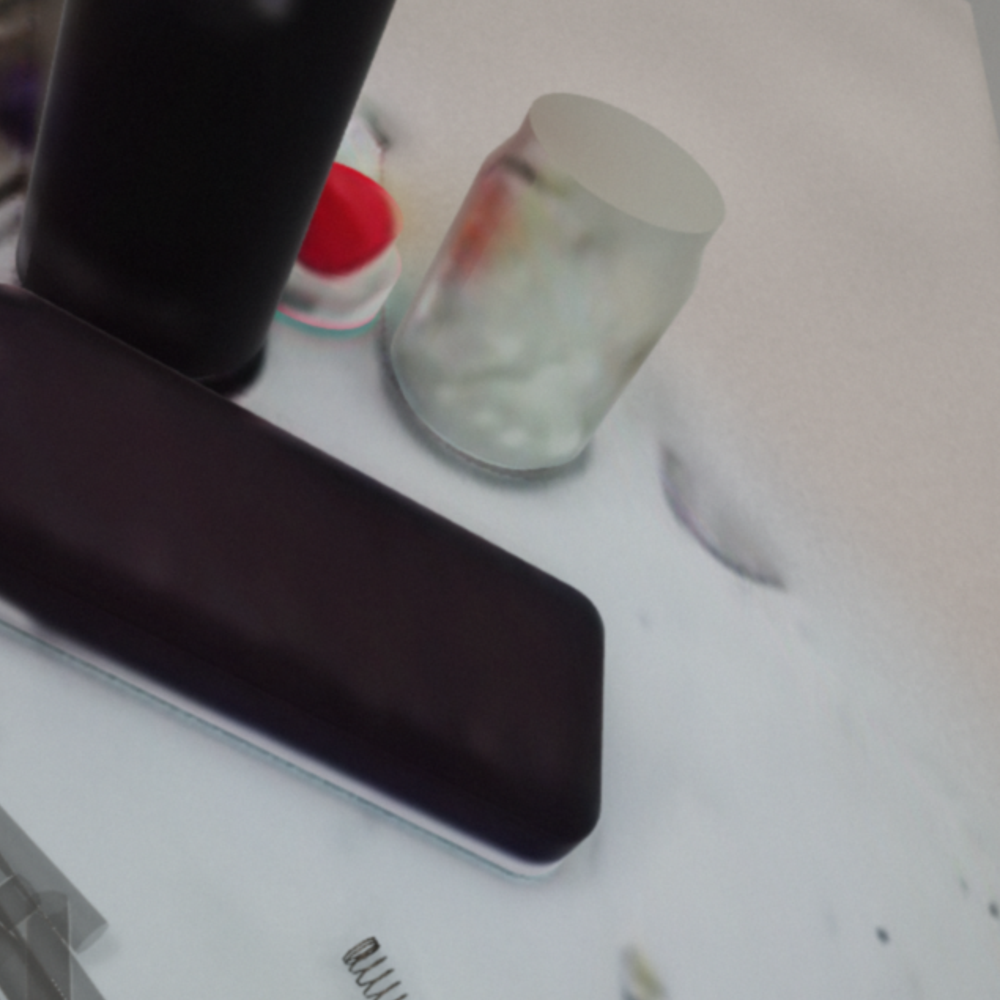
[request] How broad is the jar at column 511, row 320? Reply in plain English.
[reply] About 6.0cm, judging by the image.
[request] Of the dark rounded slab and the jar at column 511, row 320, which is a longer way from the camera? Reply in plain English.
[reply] The jar, it's more distant.
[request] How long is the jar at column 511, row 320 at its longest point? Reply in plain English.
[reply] Approximately 9.4cm.
